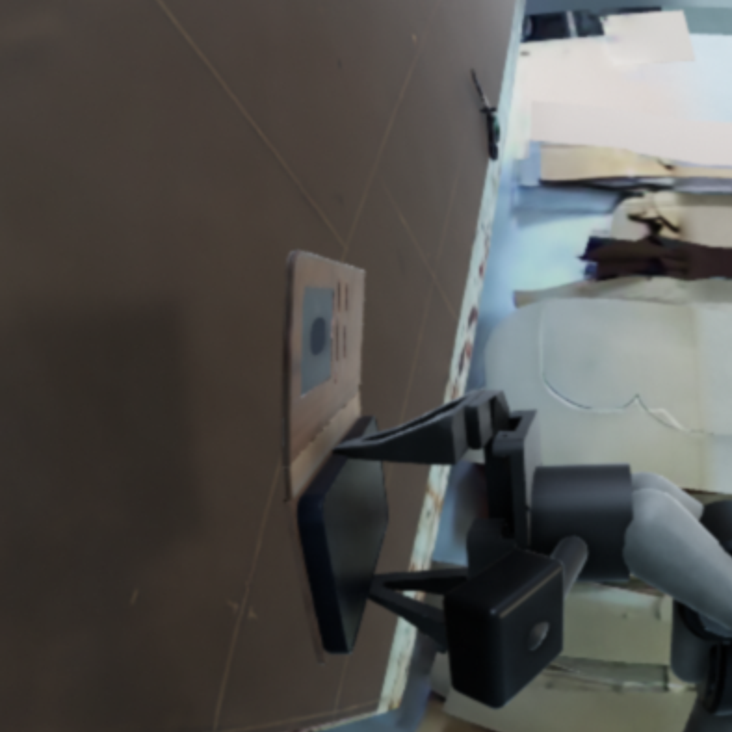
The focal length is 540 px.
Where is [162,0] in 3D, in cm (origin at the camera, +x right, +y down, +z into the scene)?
(-17.2, -30.0, 35.3)

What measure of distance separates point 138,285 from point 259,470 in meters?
0.217

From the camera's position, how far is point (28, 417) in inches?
11.57

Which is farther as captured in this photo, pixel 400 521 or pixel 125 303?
pixel 400 521

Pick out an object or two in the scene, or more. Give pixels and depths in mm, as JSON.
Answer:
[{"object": "smartphone", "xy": [353, 526], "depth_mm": 260}]

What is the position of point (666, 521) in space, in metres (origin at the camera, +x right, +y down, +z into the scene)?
(0.124, 0.064, 0.192)

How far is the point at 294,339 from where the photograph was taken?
201 mm

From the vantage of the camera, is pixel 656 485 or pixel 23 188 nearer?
pixel 656 485

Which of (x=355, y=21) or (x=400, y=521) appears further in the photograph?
(x=400, y=521)

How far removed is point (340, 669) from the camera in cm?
63.8

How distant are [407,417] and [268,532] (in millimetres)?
347

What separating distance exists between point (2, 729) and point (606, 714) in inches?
53.44

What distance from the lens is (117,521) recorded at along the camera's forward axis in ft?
1.164

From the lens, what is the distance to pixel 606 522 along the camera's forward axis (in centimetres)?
20.4

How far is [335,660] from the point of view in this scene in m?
0.626

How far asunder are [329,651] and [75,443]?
22.5 cm

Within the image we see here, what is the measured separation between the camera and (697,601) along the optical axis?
17.9cm

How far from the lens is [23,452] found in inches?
11.38
